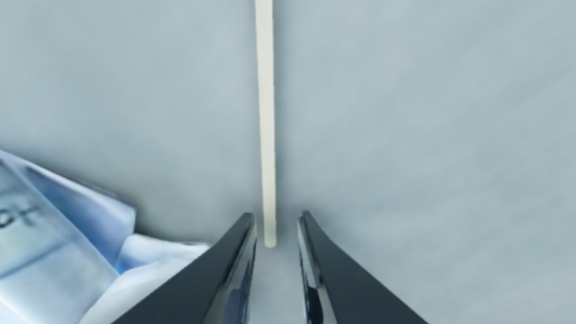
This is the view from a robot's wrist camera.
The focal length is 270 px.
How far are the tips of the gripper jaws from the spot at (259, 163)?
(1) 3.3 cm (2) 1.6 cm (3) 6.9 cm
(1) 3.3 cm

How far are the tips of the gripper jaws from the spot at (216, 159)?
(1) 4.3 cm (2) 1.0 cm (3) 2.1 cm
(1) 4.3 cm

How far are the tips of the gripper jaws from the spot at (559, 203)?
(1) 6.8 cm (2) 13.9 cm
(2) 13.9 cm

